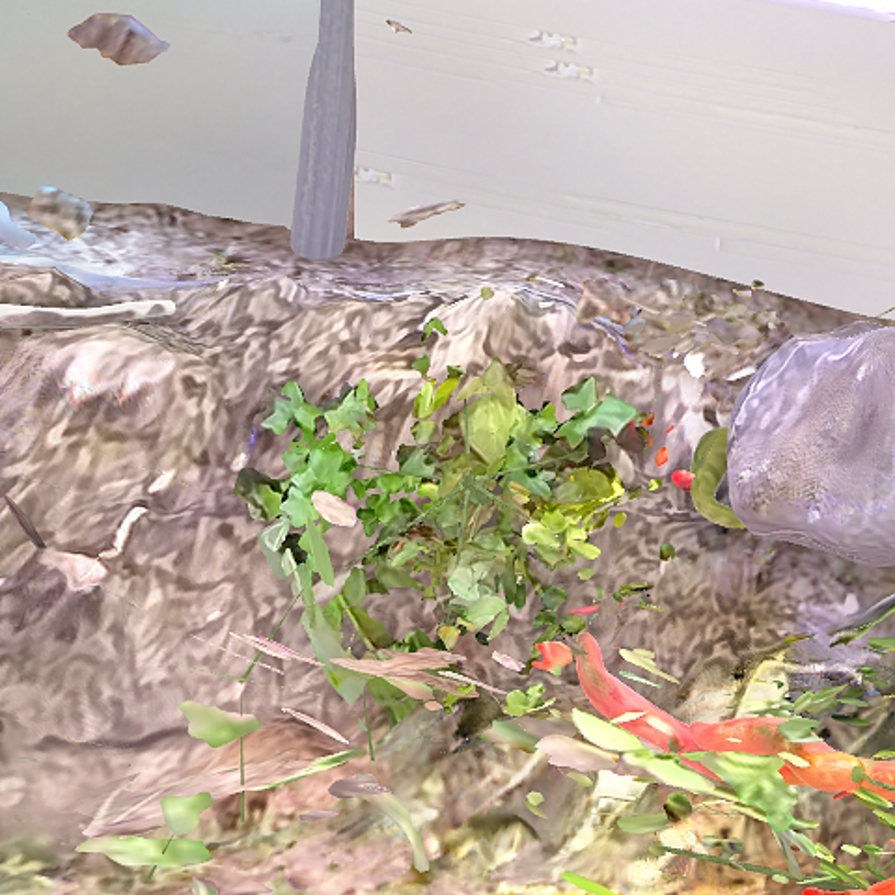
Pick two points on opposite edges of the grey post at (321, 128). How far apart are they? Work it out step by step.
Actual span: about 2.9 cm
Endpoints: (302, 126), (355, 132)
Span in the image = sqrt((355 - 302)^2 + (132 - 126)^2) = 53 px
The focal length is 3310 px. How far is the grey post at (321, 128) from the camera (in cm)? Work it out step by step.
Distance = focal length * actual span / span in the image = 3310 * 2.9 / 53 = 181.1 cm
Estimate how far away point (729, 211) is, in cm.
179.7
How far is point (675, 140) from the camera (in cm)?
177.7
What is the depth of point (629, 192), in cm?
180.5
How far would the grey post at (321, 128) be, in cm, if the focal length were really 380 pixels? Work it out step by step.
Distance = focal length * actual span / span in the image = 380 * 2.9 / 53 = 20.8 cm
